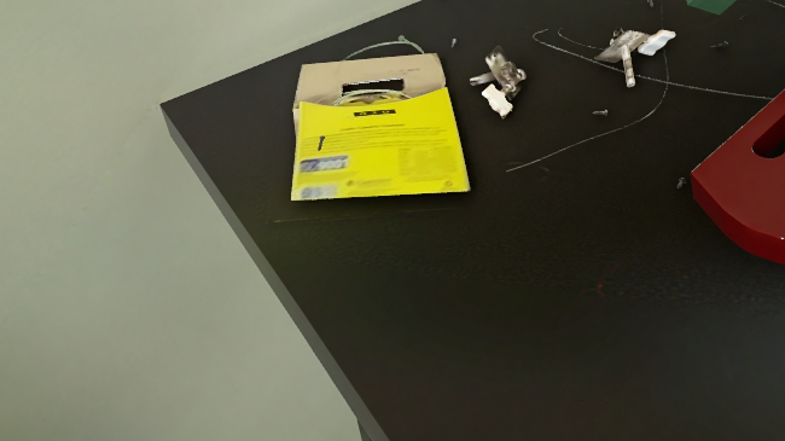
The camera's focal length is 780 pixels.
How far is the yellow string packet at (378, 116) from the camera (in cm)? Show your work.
True size ≈ 10.7 cm
Endpoints: (294, 121), (454, 112)
Apparent size = √((454 − 294)² + (121 − 112)²) = 160 px
Depth = focal length × true size ÷ apparent size = 780 × 10.7 ÷ 160 = 52.2 cm
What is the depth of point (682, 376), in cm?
33.7
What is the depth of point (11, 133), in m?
0.565
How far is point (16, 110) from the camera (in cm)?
55.9
